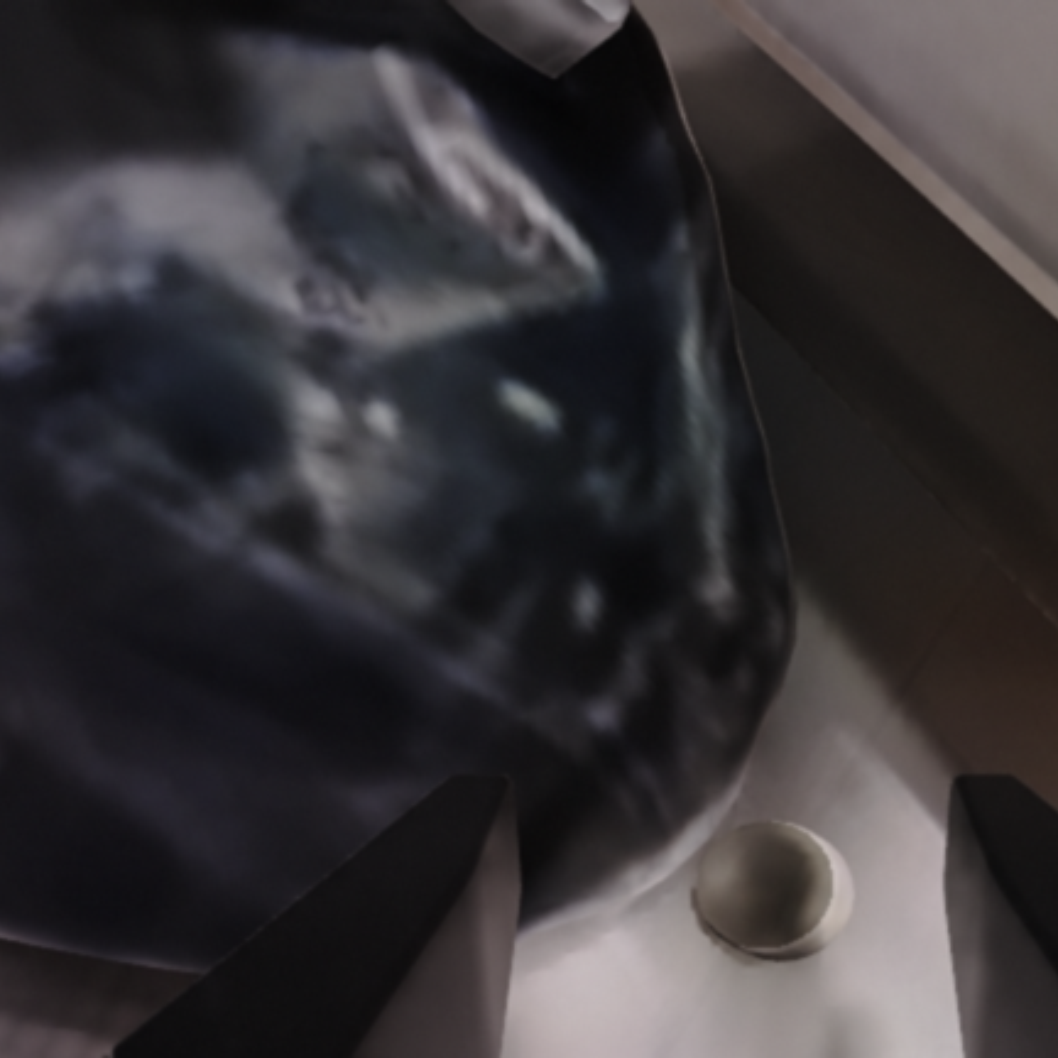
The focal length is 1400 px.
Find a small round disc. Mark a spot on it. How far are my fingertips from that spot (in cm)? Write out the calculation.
Where the fingertips would meet: at (732, 839), depth ~ 9.8 cm
Small round disc: at (743, 875), depth ~ 13.4 cm
Forward = object depth - fingertip depth = 13.4 - 9.8 = 3.6 cm
Right of the fingertips ~ 0.1 cm
Down from the fingertips ~ 1.2 cm
Distance = sqrt(forward**2 + right**2 + down**2) = sqrt(3.6**2 + 0.1**2 + 1.2**2) = 3.8 cm
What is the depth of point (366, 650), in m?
0.119
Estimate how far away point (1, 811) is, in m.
0.112
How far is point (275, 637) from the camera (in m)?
0.115
